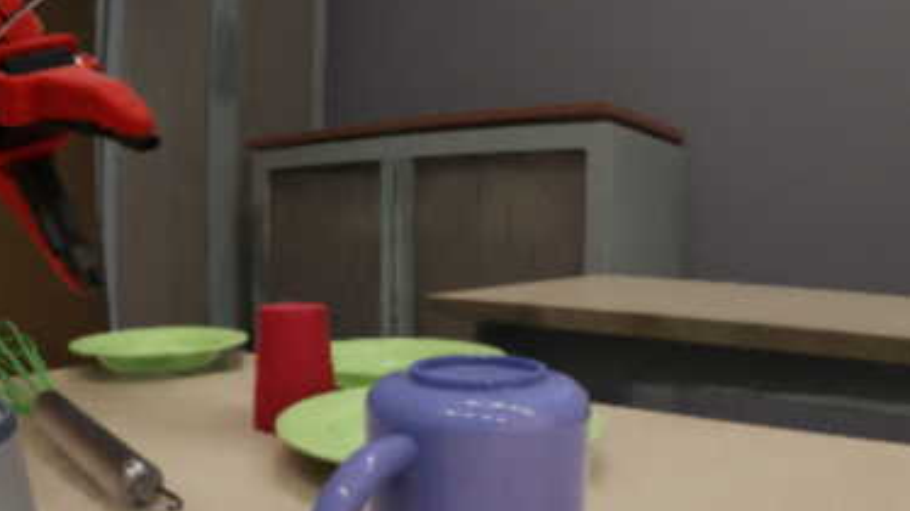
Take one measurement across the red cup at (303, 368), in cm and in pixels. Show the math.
Real span ≈ 3.5 cm
Edges: (256, 368), (333, 368)
Span in the image = 333 - 256 = 77 px
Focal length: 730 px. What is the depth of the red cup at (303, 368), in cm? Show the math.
Depth = focal length × real span / span in the image = 730 × 3.5 / 77 = 33.2 cm
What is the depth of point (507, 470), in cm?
13.2
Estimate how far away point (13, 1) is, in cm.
24.7
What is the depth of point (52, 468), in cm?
25.6
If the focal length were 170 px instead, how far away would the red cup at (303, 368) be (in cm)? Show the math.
Depth = focal length × real span / span in the image = 170 × 3.5 / 77 = 7.7 cm
